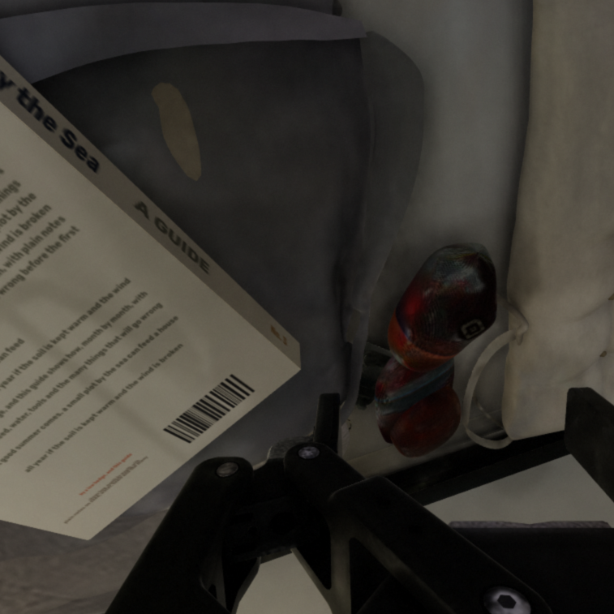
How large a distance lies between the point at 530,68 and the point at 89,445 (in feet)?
0.997

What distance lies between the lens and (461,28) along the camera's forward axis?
0.254m

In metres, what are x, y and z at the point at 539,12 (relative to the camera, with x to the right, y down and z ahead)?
(0.120, -0.151, 0.235)

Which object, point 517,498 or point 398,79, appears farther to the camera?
point 517,498

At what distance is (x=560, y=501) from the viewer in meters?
0.374

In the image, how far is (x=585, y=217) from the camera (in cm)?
27.5

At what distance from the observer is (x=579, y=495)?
1.227 ft

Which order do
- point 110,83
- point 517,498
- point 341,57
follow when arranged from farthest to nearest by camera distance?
point 517,498 → point 341,57 → point 110,83

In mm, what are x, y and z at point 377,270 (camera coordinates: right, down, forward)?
(43, -22, 281)

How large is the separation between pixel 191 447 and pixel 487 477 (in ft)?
0.970

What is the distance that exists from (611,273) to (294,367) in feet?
0.739

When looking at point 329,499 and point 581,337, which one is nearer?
point 329,499

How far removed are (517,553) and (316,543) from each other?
0.050 meters

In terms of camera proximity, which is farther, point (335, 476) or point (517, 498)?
point (517, 498)

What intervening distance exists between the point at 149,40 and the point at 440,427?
0.336 m

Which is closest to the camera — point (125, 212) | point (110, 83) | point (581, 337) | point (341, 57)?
point (125, 212)

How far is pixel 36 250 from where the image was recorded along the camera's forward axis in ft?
0.477

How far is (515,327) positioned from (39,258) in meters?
0.332

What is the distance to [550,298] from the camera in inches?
12.37

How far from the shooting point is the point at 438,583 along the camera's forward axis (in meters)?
0.065

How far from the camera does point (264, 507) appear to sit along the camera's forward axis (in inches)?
4.07

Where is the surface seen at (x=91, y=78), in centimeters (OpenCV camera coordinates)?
(-7.9, -8.4, 17.7)

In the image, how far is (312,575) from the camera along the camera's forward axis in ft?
0.337
